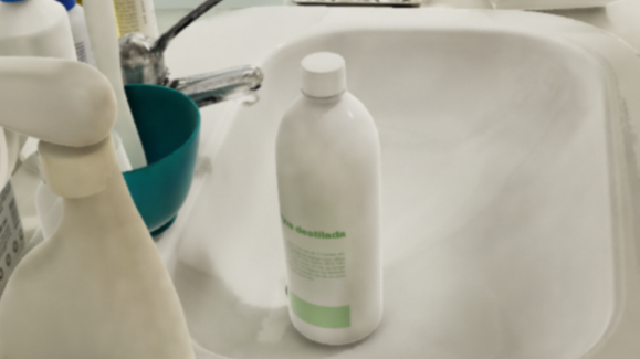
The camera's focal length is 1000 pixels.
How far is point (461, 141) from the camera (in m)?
0.980
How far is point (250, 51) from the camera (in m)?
0.982
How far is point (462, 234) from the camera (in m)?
0.910
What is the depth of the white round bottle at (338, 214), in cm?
77.2
